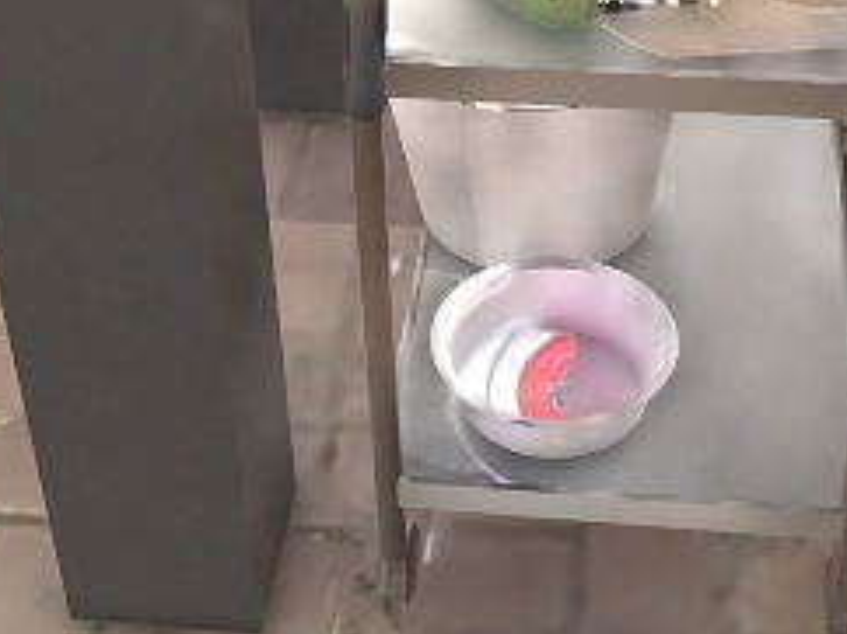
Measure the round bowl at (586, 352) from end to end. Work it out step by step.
True span ~ 16.1 cm
Edges: (479, 273), (633, 426)
Span in pixels = sqrt((633 - 479)**2 + (426 - 273)**2) = 217 px
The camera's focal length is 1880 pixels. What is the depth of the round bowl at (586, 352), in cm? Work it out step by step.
Depth = focal length * true span / span in pixels = 1880 * 16.1 / 217 = 139.5 cm
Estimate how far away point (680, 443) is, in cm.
128.9
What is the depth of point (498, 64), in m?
1.050
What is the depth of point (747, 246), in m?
1.452
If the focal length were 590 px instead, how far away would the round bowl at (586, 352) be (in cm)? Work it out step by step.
Depth = focal length * true span / span in pixels = 590 * 16.1 / 217 = 43.8 cm
